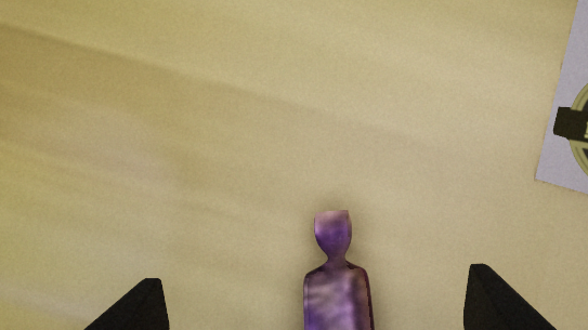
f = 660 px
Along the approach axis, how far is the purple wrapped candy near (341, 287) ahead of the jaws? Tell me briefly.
Approx. 2.8 in.
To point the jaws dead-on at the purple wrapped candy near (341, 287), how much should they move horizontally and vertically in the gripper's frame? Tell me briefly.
It's 0.2 in to the right and 2.6 in down.
